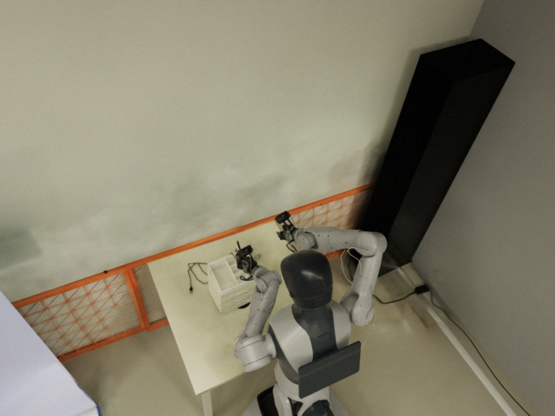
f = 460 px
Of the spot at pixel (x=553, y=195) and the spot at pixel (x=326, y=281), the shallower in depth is the spot at pixel (x=326, y=281).
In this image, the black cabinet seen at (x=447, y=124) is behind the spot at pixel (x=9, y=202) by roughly 0.47m.
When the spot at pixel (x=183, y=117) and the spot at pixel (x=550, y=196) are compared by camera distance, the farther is the spot at pixel (x=550, y=196).
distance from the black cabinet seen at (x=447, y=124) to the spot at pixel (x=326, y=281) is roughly 1.26m
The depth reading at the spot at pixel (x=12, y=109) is 1.66m.
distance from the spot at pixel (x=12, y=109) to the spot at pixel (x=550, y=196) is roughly 2.49m
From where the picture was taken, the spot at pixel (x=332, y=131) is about 2.56m away.
